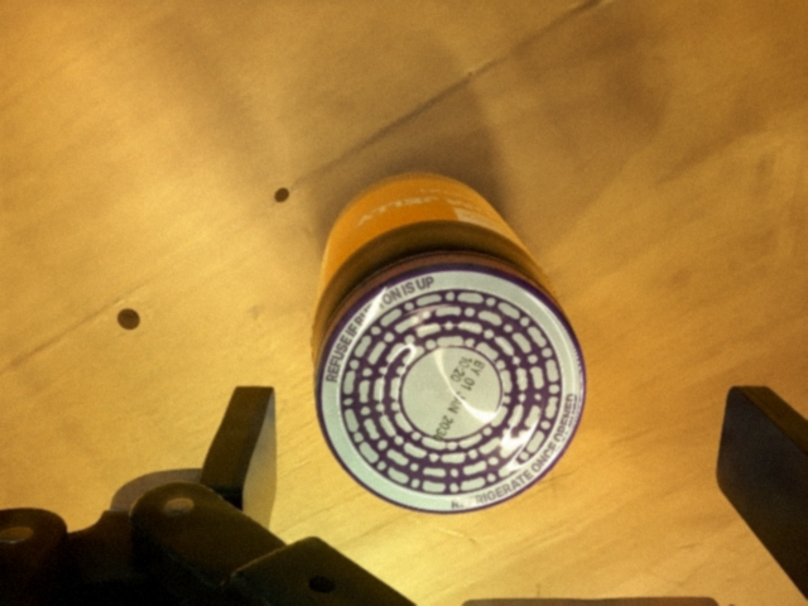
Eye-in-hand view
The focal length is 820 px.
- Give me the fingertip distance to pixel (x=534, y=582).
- Roughly 23.1 cm
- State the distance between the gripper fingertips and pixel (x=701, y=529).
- Roughly 24.2 cm
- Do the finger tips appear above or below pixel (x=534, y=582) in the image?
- Above
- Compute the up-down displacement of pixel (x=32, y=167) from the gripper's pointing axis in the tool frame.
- Up: 2.7 cm
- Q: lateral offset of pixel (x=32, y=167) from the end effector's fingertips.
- Left: 14.5 cm
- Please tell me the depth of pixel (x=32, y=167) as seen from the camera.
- Roughly 30.3 cm
